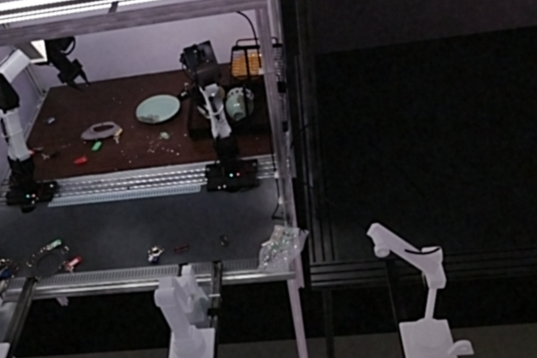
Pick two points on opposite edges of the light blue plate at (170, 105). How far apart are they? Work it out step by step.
True span ≈ 20.1 cm
Edges: (136, 116), (179, 101)
Span in pixels = √((179 - 136)² + (116 - 101)²) = 46 px
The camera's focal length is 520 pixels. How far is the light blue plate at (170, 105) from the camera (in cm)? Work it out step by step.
Distance = focal length × true span / span in pixels = 520 × 20.1 / 46 = 227.2 cm
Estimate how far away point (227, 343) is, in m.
2.36
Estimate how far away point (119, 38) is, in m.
2.38
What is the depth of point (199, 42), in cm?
238.9
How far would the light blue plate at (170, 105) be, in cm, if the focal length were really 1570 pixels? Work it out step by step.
Distance = focal length × true span / span in pixels = 1570 × 20.1 / 46 = 686.0 cm
